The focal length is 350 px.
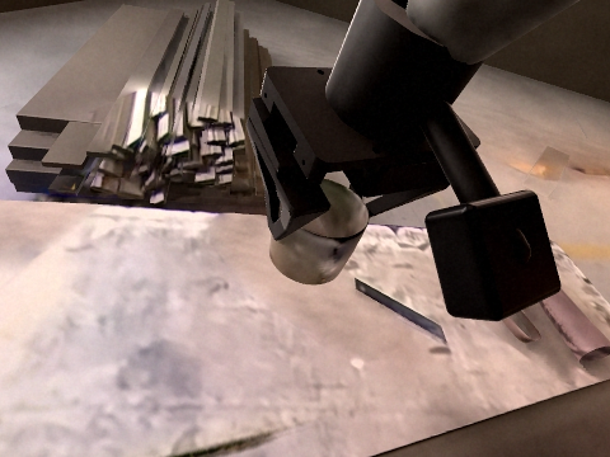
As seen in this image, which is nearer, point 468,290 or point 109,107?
point 468,290

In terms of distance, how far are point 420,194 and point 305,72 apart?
0.094m

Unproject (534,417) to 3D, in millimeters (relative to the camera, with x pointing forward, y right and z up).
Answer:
(258, 165, -136)

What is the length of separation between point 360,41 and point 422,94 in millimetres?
32

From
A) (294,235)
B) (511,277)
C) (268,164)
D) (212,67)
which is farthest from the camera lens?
(212,67)

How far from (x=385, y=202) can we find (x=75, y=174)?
1.330 metres

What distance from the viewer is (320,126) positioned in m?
0.152

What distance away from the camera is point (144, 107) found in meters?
1.499

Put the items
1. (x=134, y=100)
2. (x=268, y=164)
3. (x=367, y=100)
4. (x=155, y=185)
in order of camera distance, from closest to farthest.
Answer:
1. (x=367, y=100)
2. (x=268, y=164)
3. (x=155, y=185)
4. (x=134, y=100)

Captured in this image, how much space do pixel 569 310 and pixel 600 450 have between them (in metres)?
0.159

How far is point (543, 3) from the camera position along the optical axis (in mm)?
112

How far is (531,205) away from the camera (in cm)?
13.5

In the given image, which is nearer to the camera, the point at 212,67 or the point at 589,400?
the point at 589,400

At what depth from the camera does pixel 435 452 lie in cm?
22.7

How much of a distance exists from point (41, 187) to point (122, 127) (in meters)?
0.426

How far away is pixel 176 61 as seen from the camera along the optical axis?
5.993 feet

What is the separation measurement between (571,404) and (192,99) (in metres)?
1.580

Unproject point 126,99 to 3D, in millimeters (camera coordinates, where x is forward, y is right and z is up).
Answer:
(1476, -767, 554)

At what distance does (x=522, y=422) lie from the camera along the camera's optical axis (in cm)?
25.3

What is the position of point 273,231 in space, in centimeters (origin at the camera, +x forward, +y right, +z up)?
(22.8, -2.1, -0.2)

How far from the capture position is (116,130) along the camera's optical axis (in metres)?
1.297

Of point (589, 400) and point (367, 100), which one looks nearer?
point (367, 100)

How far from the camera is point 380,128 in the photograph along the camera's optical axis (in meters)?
0.153
